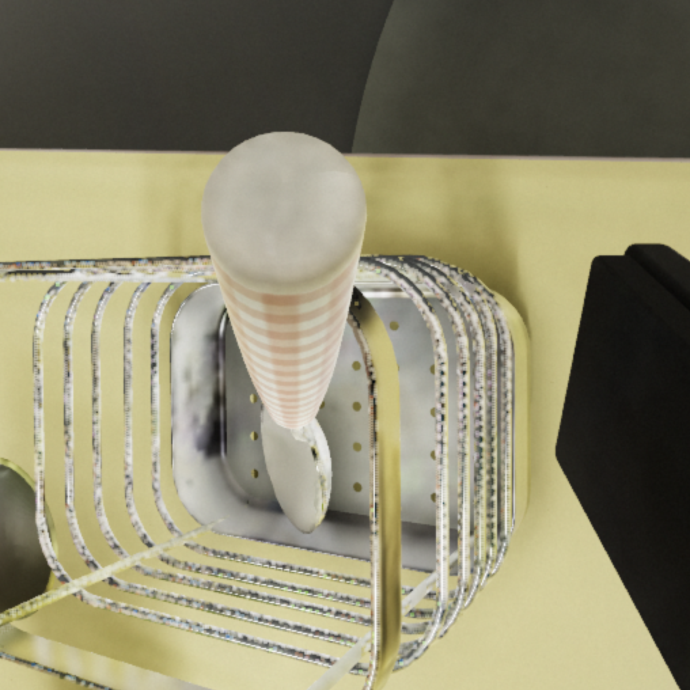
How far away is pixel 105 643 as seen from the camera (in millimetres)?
279

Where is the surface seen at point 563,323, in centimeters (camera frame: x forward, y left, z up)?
(20.2, -5.4, 0.5)

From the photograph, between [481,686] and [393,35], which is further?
[393,35]

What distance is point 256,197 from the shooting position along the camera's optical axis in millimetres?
65

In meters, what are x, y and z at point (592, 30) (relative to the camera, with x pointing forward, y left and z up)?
(0.890, -0.274, 0.350)

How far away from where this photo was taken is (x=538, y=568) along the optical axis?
0.688ft

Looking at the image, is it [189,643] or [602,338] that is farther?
[189,643]

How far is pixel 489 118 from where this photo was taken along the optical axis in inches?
37.31

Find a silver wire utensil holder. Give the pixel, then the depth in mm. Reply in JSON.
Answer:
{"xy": [492, 482], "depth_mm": 169}

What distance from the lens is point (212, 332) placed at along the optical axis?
9.51 inches

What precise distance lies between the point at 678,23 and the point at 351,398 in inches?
31.57

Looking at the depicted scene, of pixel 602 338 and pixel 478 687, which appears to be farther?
pixel 478 687

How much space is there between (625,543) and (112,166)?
23.2cm

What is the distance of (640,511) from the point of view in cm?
6.5

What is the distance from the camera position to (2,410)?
11.58 inches

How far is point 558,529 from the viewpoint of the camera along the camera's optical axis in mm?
207

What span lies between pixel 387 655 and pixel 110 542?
107mm

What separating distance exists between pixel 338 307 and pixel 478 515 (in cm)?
9.1
